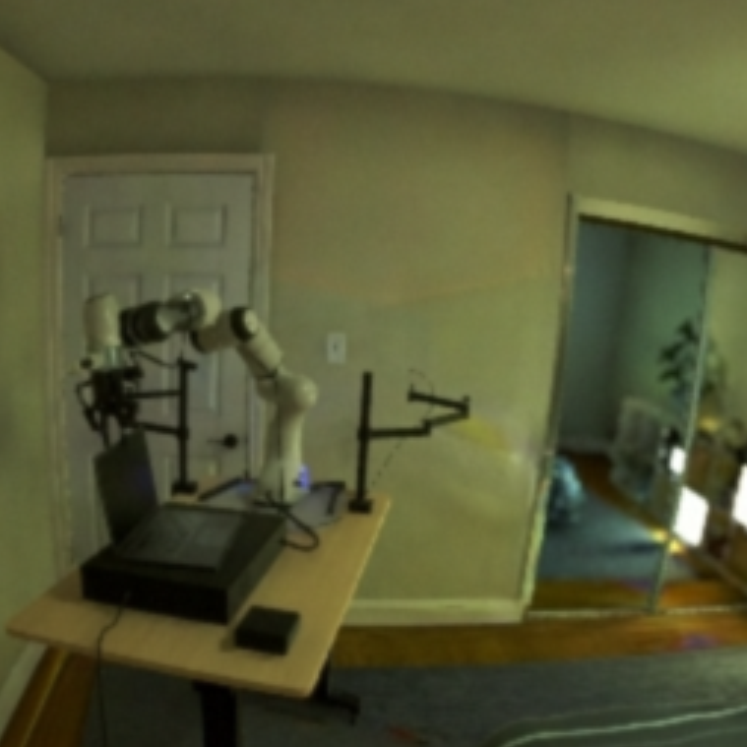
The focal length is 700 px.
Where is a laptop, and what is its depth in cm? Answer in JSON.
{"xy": [122, 473], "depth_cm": 158.8}
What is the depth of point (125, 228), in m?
2.69
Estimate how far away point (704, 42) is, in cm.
150.2
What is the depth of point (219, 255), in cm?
274.8
